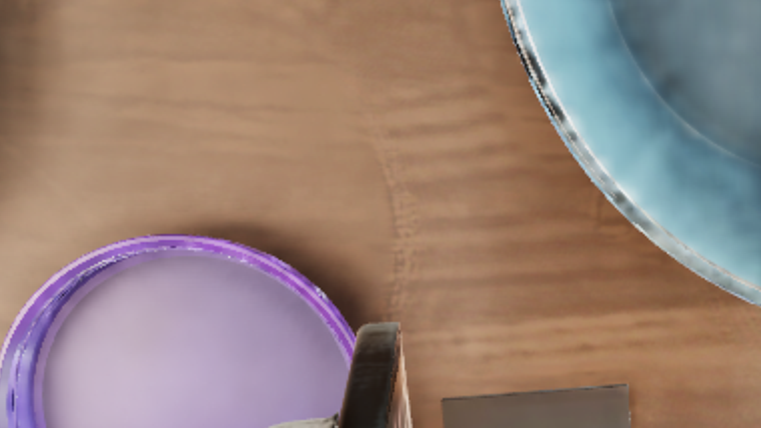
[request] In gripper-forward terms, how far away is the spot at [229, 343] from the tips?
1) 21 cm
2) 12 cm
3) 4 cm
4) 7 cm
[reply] 4
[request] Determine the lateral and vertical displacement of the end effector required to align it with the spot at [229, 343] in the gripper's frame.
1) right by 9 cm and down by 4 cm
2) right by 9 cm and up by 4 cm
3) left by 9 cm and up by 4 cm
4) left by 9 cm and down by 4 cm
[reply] 4
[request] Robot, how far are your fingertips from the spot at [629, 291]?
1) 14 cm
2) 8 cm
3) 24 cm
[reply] 2
